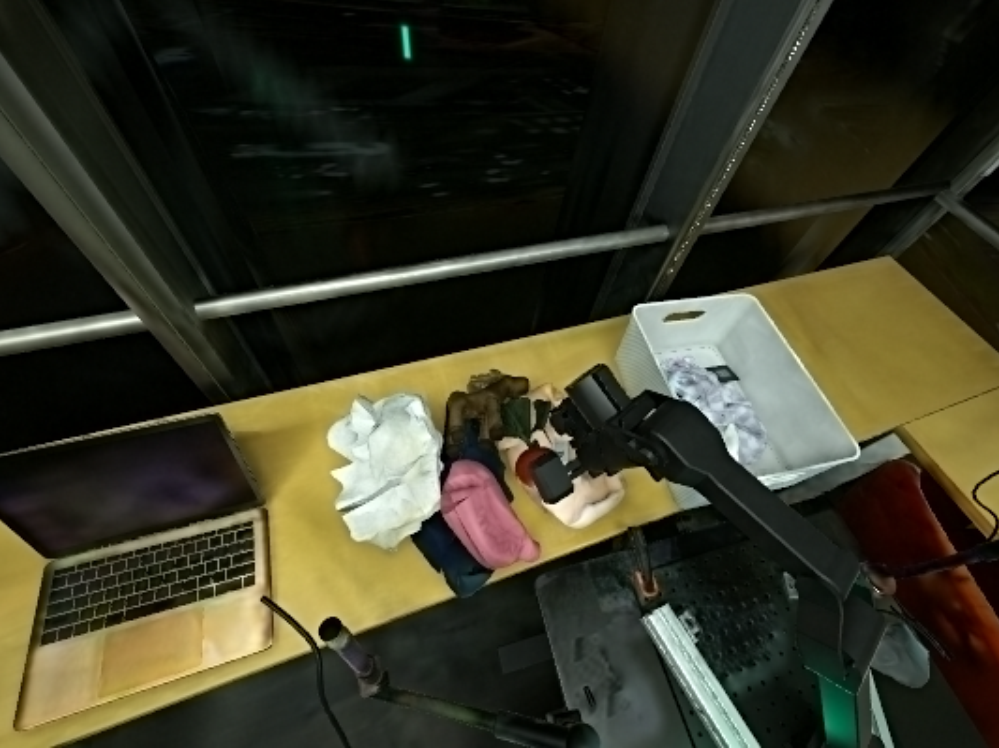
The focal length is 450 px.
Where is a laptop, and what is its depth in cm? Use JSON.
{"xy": [180, 615], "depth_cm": 65.4}
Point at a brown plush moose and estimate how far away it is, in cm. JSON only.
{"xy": [484, 398], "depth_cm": 84.5}
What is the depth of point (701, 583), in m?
0.749
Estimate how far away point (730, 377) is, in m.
1.012
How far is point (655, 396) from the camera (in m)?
0.521
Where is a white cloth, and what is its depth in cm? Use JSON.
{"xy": [390, 469], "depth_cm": 72.9}
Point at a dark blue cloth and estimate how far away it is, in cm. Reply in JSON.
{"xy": [437, 544], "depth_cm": 71.8}
